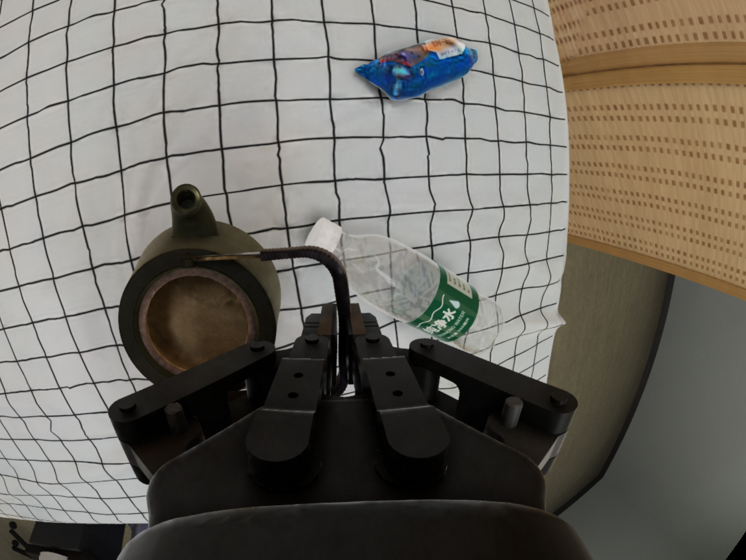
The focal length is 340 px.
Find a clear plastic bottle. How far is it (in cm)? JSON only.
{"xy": [406, 289], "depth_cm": 26.3}
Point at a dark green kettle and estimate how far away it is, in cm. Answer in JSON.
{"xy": [211, 312], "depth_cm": 19.9}
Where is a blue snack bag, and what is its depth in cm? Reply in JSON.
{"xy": [435, 72], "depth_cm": 24.8}
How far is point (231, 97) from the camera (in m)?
0.243
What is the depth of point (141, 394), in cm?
7.6
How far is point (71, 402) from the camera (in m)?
0.257
